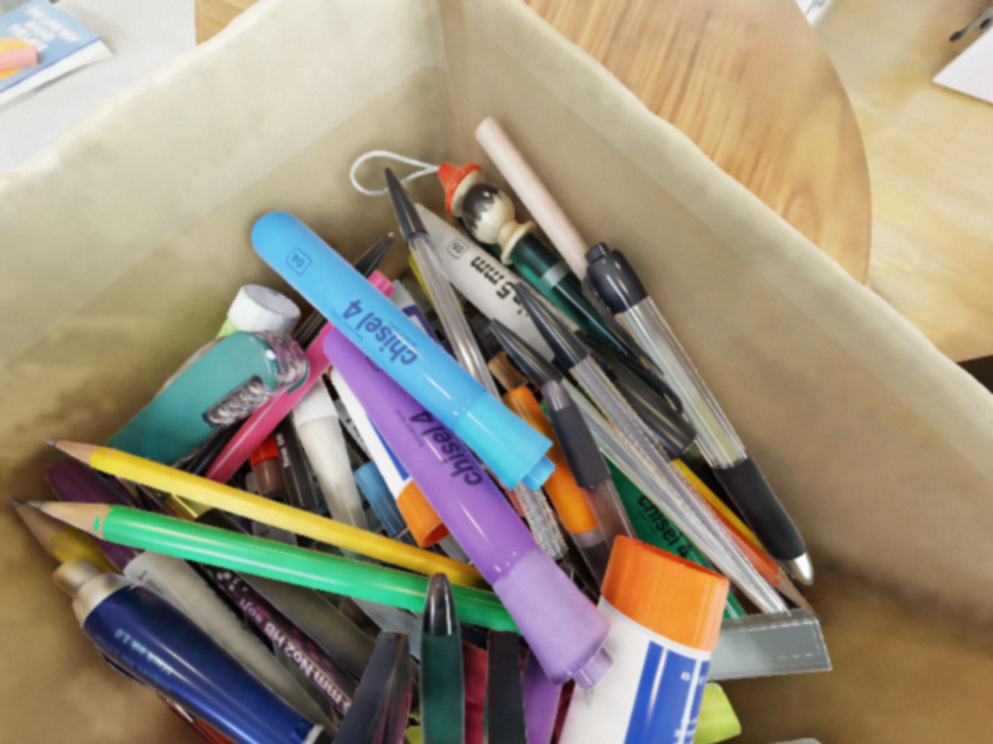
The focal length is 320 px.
gripper axis vs the blue marker seen at (410, 350): inside 40 mm?
no

In a straight line, how far is the yellow pencil seen at (174, 481) from the fingertips? Answer in a sentence.
From the end effector fingertips to the yellow pencil seen at (174, 481) it is 93 mm.

In the direction the gripper is pointing, how far off is the green pencil seen at (190, 537)? Answer in a sentence.
Looking down the gripper's axis, the fingertips are behind the green pencil seen at (190, 537) by 13 mm.

Left or right: which way must the jaws travel to line up with pixel (253, 58)? Answer in a sentence.
The lateral correction needed for pixel (253, 58) is to the left.

